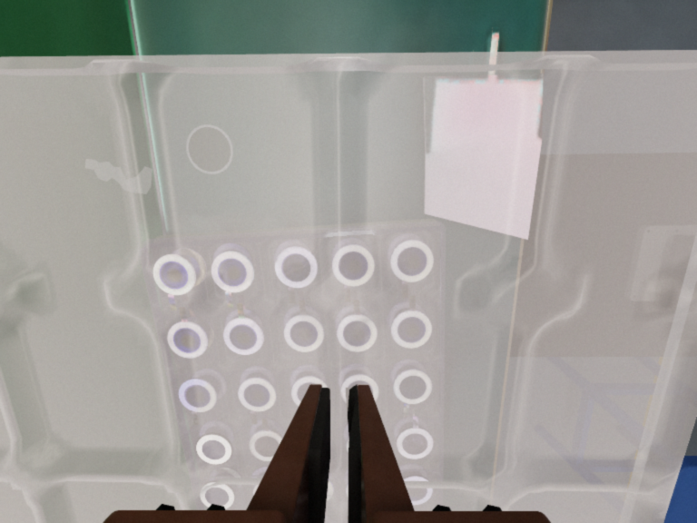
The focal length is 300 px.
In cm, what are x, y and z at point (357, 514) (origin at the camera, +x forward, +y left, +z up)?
(7.0, -0.2, -5.9)

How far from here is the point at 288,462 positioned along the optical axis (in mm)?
64

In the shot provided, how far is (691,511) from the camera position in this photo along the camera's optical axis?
72.7cm

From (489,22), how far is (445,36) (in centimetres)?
4.1

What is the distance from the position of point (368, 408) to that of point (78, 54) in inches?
16.00

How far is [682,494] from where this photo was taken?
716mm

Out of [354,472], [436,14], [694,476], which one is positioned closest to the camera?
[354,472]

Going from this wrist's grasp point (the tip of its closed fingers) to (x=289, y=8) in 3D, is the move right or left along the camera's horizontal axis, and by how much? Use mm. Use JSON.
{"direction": "left", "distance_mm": 50}

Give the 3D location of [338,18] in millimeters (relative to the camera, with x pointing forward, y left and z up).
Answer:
(273, 9, 222)

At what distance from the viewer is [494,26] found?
0.894 feet

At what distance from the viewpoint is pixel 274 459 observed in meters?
0.065

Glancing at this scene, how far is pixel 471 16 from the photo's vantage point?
10.67 inches

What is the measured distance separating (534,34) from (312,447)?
369 mm

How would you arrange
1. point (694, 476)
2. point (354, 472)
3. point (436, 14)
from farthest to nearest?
1. point (694, 476)
2. point (436, 14)
3. point (354, 472)

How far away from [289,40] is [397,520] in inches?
13.53

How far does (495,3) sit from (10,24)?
44.9cm

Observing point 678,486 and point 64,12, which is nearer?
point 64,12

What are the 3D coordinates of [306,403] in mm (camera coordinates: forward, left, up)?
(91, 13, -43)

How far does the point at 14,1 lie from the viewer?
275 mm

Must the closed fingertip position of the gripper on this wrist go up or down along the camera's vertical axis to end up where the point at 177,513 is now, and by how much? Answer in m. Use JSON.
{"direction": "up", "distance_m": 0.019}

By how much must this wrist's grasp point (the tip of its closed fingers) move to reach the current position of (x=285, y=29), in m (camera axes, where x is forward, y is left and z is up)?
(0.171, 0.055, 0.271)

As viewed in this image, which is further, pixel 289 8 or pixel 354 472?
pixel 289 8

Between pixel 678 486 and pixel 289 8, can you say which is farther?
pixel 678 486

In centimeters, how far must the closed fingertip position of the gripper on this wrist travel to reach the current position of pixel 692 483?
112.3

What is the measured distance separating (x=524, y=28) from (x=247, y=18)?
254 mm

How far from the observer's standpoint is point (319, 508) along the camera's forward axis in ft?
0.228

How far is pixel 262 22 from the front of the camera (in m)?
0.275
